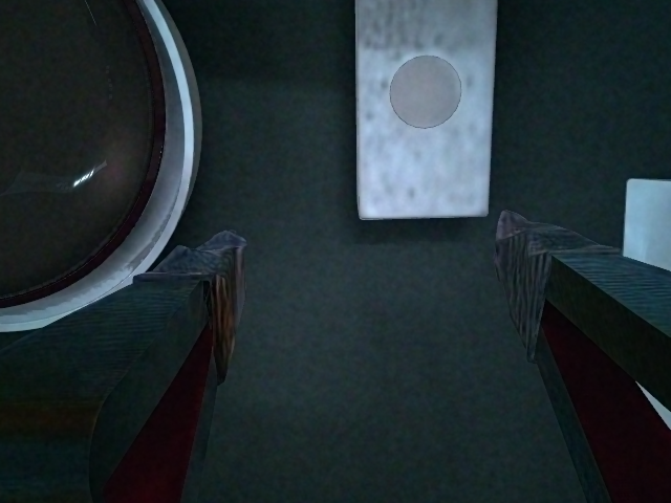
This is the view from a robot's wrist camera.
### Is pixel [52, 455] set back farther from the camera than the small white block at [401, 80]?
no

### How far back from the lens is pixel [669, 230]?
8.6 in

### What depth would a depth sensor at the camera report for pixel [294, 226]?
8.8 in

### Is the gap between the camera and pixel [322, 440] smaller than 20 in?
yes

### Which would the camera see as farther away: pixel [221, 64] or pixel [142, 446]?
pixel [221, 64]

